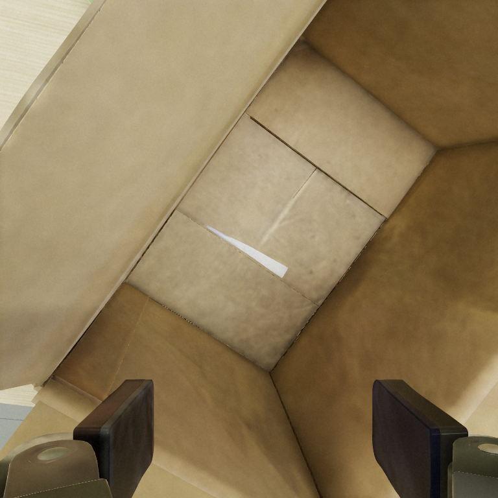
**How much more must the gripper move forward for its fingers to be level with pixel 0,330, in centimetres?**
5.1 cm.

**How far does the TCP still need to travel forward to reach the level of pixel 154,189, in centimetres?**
7.9 cm.

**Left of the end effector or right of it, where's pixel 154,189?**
Left.

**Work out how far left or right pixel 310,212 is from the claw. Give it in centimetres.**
6.6 cm to the right.

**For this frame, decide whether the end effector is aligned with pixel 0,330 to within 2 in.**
No.

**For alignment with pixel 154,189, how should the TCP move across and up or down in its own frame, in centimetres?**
4.8 cm to the left, then 7.2 cm up.

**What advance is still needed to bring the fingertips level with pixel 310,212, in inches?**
14.8 in.

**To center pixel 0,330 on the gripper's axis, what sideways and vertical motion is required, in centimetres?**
10.3 cm to the left, then 1.2 cm up.

